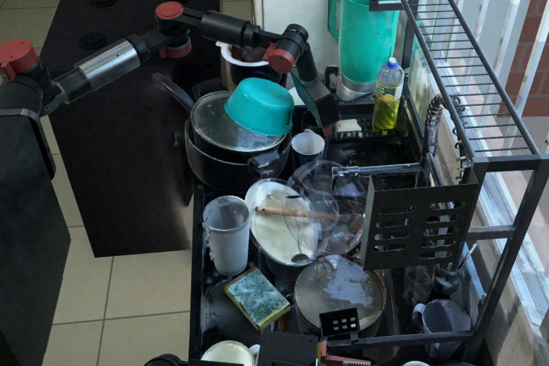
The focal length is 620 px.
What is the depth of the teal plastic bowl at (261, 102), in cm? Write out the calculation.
True size ≈ 15.2 cm
Edge pixels: (231, 96), (292, 116)
Size in the image = √((292 - 231)² + (116 - 96)²) = 64 px
Distance = focal length × true size / size in the image = 620 × 15.2 / 64 = 147.2 cm
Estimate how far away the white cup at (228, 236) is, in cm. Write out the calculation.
True size ≈ 8.5 cm
Edge pixels: (207, 236), (249, 236)
Size in the image = 249 - 207 = 42 px
Distance = focal length × true size / size in the image = 620 × 8.5 / 42 = 125.5 cm
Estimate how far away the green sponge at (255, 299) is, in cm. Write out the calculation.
True size ≈ 8.1 cm
Edge pixels: (241, 311), (272, 285)
Size in the image = √((272 - 241)² + (311 - 285)²) = 40 px
Distance = focal length × true size / size in the image = 620 × 8.1 / 40 = 125.5 cm
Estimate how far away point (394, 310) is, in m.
1.318
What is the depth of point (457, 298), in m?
1.224
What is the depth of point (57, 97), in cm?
120.4
